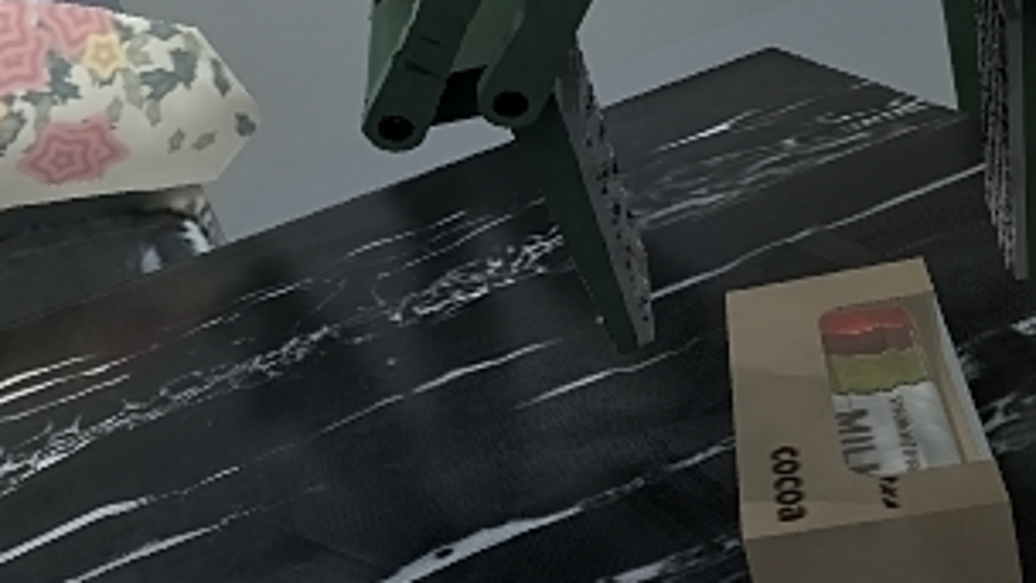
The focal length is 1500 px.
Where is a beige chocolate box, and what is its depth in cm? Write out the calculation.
Pixel: (887, 438)
Edge pixels: (739, 497), (991, 455)
Size in the image = √((991 - 739)² + (497 - 455)²) = 255 px
Real size ≈ 4.5 cm
Distance from the camera = focal length · real size / size in the image = 1500 · 4.5 / 255 = 26.5 cm
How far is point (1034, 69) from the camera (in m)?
0.245
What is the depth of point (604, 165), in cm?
27.4
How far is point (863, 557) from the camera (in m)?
0.264
